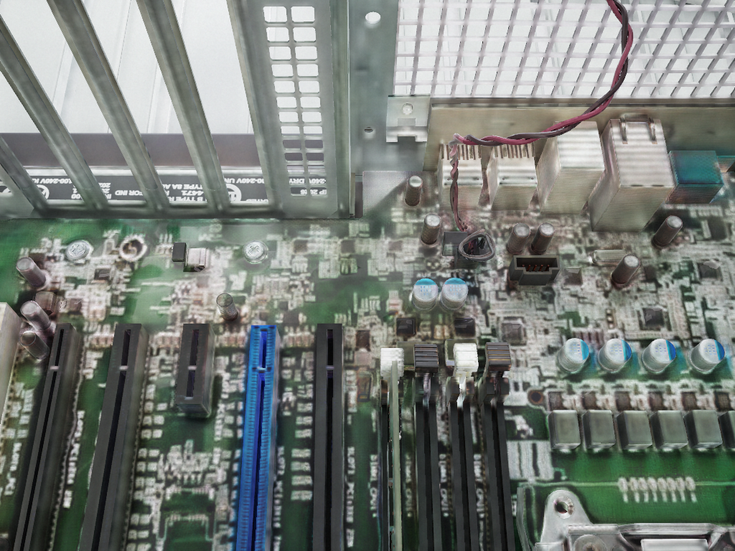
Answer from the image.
Prompt: which is nearer, the surface at (194, 517) or the surface at (257, 184)
Use a full sentence.
Response: In this photo, of the surface at (194, 517) and the surface at (257, 184), the one closer to the camera is the surface at (194, 517).

Prompt: Distance of the surface at (548, 491) from the lens in cm? Use a full sentence.
Response: The surface at (548, 491) appears at a camera distance of 21.6 centimeters.

Prompt: Depth estimate for the surface at (672, 130), please. Report lengths in cm. Use a full sentence.
Response: The surface at (672, 130) is at a depth of 24.3 centimeters.

Prompt: How long would a straight line from the surface at (257, 184) to the surface at (728, 404) be in cm? Use a full sentence.
Response: The Euclidean distance from the surface at (257, 184) to the surface at (728, 404) measures 17.0 centimeters.

Prompt: How much is the distance from the surface at (548, 491) to the surface at (672, 130) in cm? Use a full sentence.
Response: In the real scene, the surface at (548, 491) and the surface at (672, 130) are separated by 12.3 centimeters, point to point.

Prompt: Tell which is farther away: the surface at (319, 354) or the surface at (690, 219). Use a full sentence.
Response: Between the surface at (690, 219) and the surface at (319, 354), the one that lies farther from the camera is the surface at (690, 219).

Prompt: Are the camera and the surface at (728, 404) separated by more than 30 centimeters? Return a boolean.
Response: false

